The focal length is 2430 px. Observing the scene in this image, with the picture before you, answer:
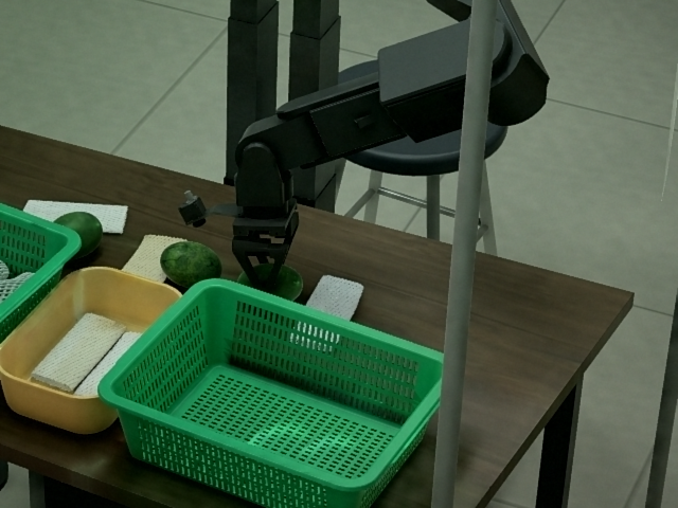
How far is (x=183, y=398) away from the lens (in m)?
2.88

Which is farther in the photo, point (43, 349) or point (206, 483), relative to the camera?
point (43, 349)

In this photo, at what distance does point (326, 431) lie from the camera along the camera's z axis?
2841mm

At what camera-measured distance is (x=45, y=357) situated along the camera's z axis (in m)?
2.93

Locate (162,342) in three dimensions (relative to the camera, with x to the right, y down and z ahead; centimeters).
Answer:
(-20.4, 10.3, 282.1)

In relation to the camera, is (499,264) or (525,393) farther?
(499,264)

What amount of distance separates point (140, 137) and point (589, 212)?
0.88 metres

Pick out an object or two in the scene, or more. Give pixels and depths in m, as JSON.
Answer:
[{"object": "green basket", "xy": [213, 300], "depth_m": 2.900}, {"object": "green avocado", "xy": [175, 259], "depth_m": 3.034}]

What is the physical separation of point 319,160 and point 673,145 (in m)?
1.97

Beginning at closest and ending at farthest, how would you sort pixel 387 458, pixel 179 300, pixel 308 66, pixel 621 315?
1. pixel 387 458
2. pixel 179 300
3. pixel 621 315
4. pixel 308 66

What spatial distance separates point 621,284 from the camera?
4.38m

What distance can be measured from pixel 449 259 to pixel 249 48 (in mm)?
470

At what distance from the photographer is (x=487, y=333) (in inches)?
118.57

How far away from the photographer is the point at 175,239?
3.13 m

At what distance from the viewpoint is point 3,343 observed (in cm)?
284.7

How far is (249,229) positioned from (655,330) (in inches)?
58.93

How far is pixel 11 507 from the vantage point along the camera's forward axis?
3829 millimetres

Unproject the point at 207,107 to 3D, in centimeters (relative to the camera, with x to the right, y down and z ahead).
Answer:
(-26.1, -29.0, 481.7)
